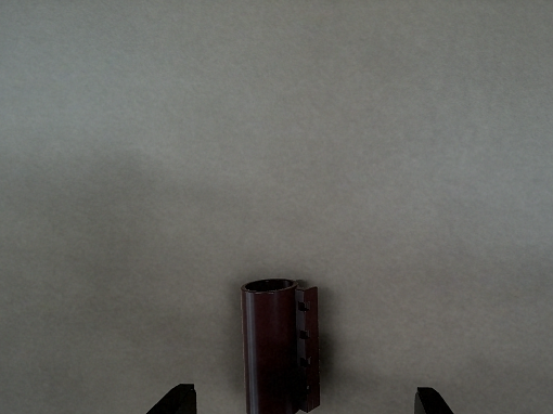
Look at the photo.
> Quick one: fingertip distance to the dark maroon hollow cylinder? I need it in cm. Return JSON.
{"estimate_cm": 3.3}
> left or right for pixel (357, 214)
Return JSON.
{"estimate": "right"}
> What's the left-right separation from the fingertips to pixel (15, 141)? I need it in cm. Return JSON. Use signs: + is right.
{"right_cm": -14.7}
> would 13 centimeters of forward travel leave the gripper short of pixel (15, 141)
Return JSON.
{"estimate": false}
> Pixel (357, 214): still ahead of the fingertips after they advance 9.6 centimeters in the direction they face? Return JSON.
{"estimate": false}
